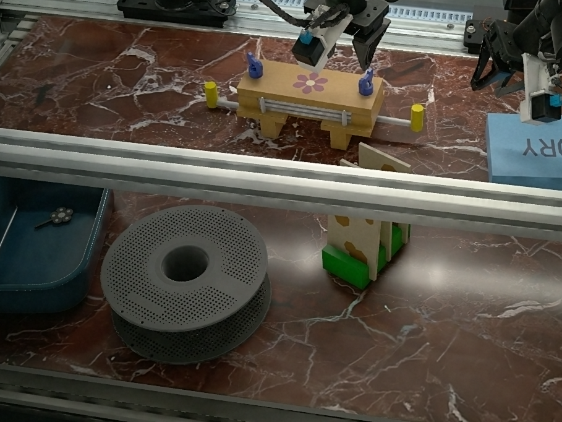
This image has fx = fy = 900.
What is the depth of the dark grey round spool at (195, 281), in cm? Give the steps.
Physical size ≈ 19.0 cm
Edges: (111, 309), (267, 258)
Apparent size = sqrt((267 - 111)^2 + (309 - 258)^2) = 164 px
Depth = focal length * physical size / apparent size = 900 * 19.0 / 164 = 104.3 cm
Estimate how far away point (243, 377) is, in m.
1.050
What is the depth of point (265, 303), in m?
1.125
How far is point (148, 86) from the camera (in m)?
1.440
